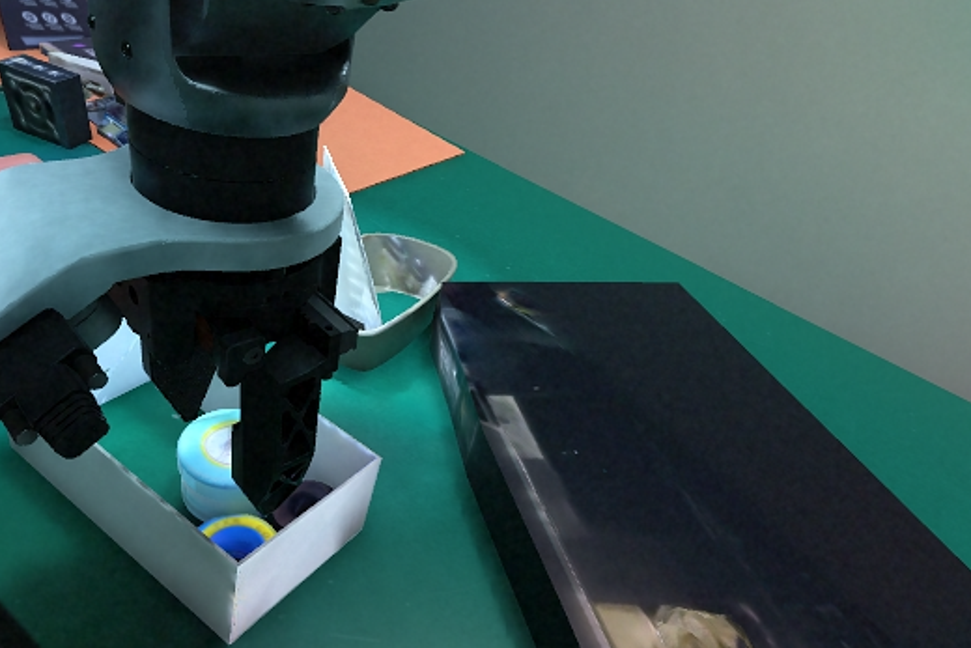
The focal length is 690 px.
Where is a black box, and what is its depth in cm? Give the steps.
Location: (60, 105)
Opposite edges: (9, 110), (83, 92)
Apparent size = √((83 - 9)² + (110 - 92)²) = 76 px
True size ≈ 6.8 cm
Depth = focal length · true size / apparent size = 690 · 6.8 / 76 = 61.7 cm
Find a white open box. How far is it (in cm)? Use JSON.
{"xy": [172, 538], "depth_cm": 29.4}
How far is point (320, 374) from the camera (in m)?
0.209
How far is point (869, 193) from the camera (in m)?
1.707
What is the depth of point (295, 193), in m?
0.188
